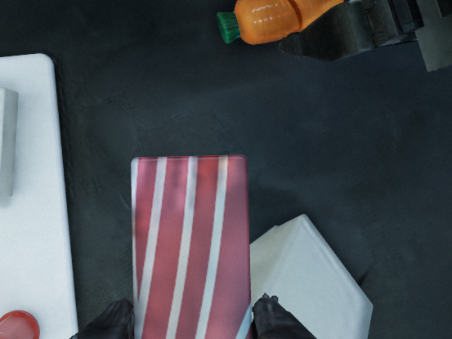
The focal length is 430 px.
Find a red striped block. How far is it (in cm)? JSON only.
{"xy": [199, 270], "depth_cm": 9.4}
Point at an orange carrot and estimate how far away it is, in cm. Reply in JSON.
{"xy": [256, 7], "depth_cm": 26.5}
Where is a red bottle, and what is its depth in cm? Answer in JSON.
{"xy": [17, 332], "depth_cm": 26.5}
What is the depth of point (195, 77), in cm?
29.9
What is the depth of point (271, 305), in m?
0.093
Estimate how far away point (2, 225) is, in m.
0.291
